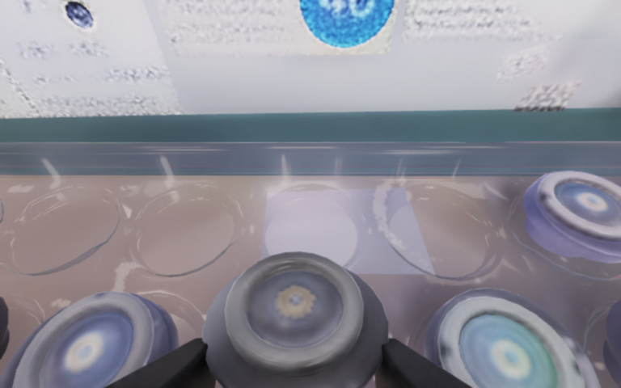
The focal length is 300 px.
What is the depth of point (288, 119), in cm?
21.6
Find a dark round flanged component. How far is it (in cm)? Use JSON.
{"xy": [308, 327], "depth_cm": 6.0}
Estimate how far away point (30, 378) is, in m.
0.068
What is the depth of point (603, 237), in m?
0.093
